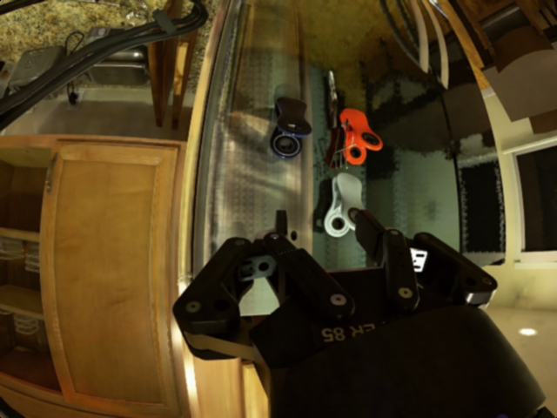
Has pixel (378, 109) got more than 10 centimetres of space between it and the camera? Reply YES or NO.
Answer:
YES
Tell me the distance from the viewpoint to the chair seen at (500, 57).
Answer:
around 67.6 centimetres
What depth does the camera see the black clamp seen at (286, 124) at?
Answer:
around 20.7 centimetres
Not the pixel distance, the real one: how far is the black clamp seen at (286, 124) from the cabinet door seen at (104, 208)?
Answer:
around 60.3 centimetres
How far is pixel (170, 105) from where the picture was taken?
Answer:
around 94.4 centimetres
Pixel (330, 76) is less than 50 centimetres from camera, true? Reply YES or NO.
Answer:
YES
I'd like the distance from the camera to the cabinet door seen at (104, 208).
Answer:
around 54.5 centimetres
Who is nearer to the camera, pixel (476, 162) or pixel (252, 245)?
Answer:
pixel (252, 245)
